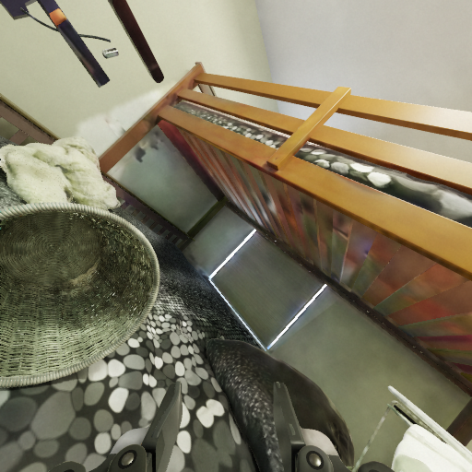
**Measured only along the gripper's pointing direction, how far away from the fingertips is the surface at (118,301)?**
approximately 32.5 cm

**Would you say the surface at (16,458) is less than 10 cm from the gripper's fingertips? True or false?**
false

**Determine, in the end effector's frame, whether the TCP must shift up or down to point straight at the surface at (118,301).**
down

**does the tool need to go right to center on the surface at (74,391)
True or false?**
false

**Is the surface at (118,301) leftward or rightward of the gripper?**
left

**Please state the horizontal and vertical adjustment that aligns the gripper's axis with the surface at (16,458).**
left by 25.4 cm, then down by 16.5 cm

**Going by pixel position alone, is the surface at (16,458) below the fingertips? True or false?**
true

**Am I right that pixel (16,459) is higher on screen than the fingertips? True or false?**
false

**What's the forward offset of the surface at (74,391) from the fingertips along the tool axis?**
approximately 22.1 cm

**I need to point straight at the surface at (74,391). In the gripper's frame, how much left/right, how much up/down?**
left by 26.6 cm, then down by 16.0 cm

